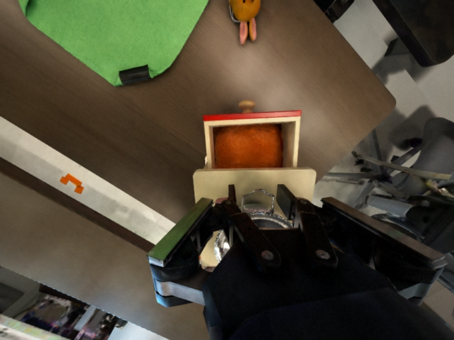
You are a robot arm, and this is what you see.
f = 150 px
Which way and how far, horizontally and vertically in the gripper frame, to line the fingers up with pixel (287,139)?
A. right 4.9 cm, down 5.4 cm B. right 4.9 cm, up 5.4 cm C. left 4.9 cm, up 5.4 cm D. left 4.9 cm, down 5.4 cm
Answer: B
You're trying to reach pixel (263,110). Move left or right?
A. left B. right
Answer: B
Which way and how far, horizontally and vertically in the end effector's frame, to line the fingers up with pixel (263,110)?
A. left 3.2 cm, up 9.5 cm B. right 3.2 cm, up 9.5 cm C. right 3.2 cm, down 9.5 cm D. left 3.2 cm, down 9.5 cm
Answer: B
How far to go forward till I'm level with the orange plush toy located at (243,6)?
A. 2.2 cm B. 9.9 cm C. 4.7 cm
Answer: B
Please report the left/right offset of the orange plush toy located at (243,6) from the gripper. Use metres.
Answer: left 0.010 m
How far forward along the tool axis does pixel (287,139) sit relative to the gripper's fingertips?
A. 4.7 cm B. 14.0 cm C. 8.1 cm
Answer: A
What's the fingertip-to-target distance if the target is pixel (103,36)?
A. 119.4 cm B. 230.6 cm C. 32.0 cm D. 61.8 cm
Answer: C
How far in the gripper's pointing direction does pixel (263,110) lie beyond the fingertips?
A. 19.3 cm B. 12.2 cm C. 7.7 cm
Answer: B
